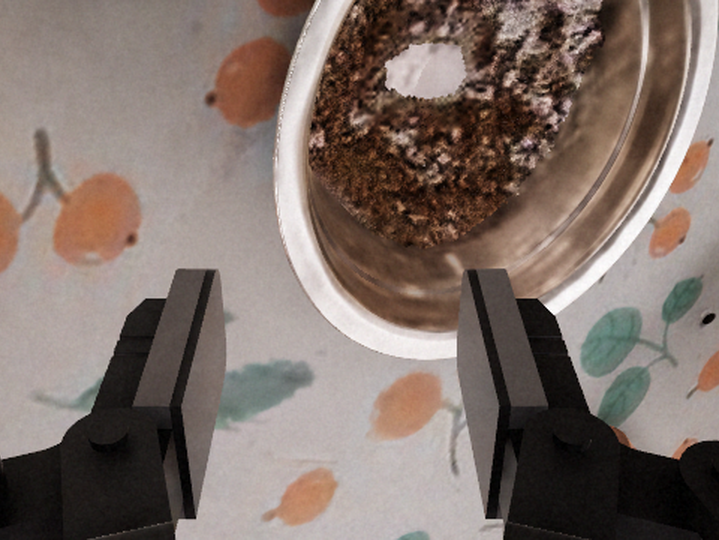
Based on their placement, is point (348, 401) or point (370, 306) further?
point (348, 401)

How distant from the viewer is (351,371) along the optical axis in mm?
297

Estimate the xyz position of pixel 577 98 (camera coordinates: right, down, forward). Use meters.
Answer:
(0.064, -0.051, 0.266)

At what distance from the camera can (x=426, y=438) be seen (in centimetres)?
33.4

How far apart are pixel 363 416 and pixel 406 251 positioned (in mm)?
78

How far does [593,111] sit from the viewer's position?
0.263 m

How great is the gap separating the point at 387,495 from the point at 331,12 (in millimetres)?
209

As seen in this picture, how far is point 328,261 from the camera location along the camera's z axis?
21.1 centimetres

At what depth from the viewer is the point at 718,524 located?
10.3cm

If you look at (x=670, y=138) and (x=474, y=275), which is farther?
(x=670, y=138)

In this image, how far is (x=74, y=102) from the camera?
206 mm

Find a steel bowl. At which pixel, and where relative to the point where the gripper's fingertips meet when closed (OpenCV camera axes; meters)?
(396, 294), offset (0.013, -0.004, 0.087)

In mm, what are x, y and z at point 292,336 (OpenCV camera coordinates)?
(-21, 21, 277)

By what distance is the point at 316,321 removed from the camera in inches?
10.99

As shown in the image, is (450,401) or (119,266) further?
(450,401)

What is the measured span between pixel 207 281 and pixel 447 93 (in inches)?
5.34

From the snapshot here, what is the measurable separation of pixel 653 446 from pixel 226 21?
1.021 feet

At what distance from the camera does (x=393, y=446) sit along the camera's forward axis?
12.81 inches
